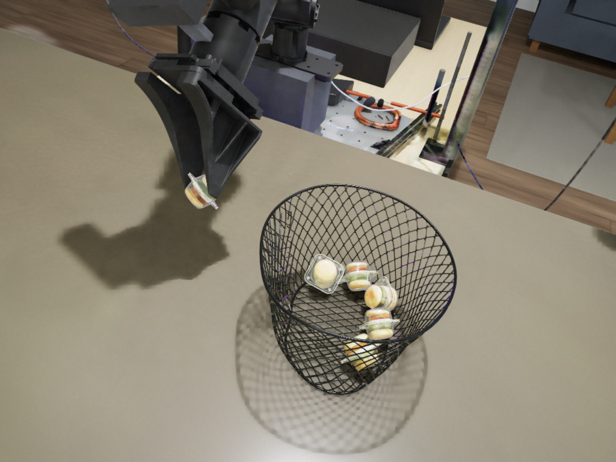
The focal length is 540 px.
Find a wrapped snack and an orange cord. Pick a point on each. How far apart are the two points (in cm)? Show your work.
Wrapped snack: at (203, 197), depth ~ 52.9 cm
Orange cord: at (381, 126), depth ~ 118.6 cm
Difference across the image ~ 32.6 cm
Depth difference = 118.6 - 52.9 = 65.7 cm
Total distance = sqrt(difference across the image**2 + depth difference**2) = sqrt(32.6**2 + 65.7**2) = 73.3 cm
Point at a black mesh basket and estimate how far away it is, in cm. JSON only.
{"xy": [274, 302], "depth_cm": 43.3}
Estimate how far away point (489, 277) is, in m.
0.640
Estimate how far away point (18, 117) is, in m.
0.756
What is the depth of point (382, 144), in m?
1.120
